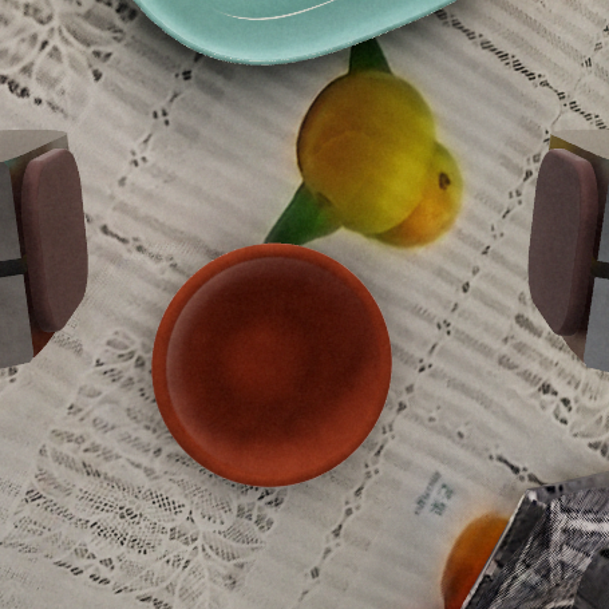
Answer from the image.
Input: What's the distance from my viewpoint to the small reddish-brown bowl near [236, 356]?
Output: 24 centimetres
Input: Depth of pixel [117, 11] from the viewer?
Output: 24 centimetres
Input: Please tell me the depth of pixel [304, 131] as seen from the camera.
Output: 25 centimetres
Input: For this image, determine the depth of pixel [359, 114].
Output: 26 centimetres
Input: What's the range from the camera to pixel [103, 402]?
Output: 24 centimetres
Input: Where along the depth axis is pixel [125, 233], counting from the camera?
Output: 24 centimetres
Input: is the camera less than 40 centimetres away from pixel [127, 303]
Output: Yes
